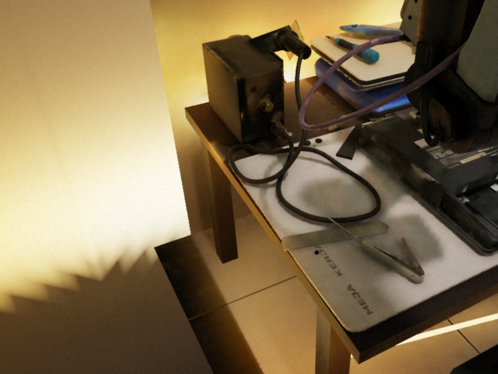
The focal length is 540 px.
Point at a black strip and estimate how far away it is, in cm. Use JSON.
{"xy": [348, 153], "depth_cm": 69.3}
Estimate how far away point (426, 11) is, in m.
0.46
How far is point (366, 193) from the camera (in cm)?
63.5
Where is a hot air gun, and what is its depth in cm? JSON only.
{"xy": [286, 37], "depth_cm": 69.8}
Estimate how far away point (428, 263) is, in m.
0.55
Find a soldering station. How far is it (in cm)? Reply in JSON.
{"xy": [237, 101], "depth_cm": 67.3}
